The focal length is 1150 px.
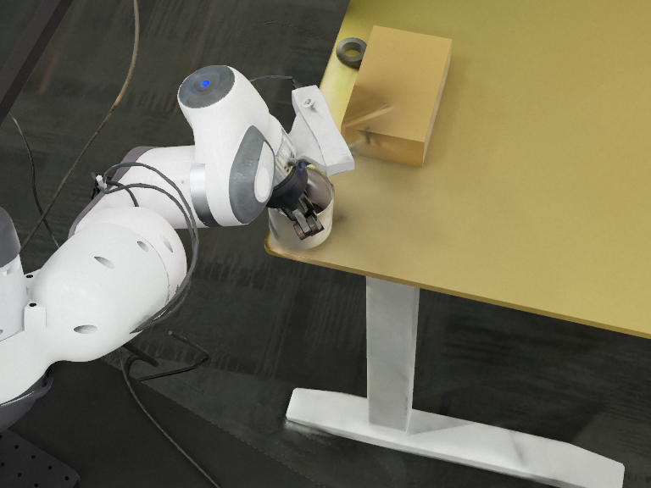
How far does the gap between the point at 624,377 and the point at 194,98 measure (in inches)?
50.69

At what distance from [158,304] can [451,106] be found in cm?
84.2

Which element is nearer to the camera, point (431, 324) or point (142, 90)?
point (431, 324)

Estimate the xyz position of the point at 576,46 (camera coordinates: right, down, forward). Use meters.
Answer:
(0.405, -0.319, 1.848)

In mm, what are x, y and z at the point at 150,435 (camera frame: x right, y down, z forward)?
(-211, 231, 1384)

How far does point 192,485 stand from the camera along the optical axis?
134.9 centimetres

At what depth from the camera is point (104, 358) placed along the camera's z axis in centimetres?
228.3

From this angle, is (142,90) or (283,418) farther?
(142,90)

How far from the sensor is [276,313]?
233.7cm

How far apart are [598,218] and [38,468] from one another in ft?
2.79

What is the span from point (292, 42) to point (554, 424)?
1124 millimetres

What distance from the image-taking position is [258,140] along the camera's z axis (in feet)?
4.25

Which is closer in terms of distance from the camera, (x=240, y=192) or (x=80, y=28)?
(x=240, y=192)

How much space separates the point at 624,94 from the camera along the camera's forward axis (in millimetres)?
1791

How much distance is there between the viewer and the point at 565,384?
7.361ft

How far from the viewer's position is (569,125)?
5.765ft

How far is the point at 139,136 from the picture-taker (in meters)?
2.60

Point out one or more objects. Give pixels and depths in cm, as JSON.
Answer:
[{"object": "thick cable", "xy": [136, 24], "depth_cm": 137.5}, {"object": "brown box", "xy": [396, 69], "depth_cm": 174.0}]
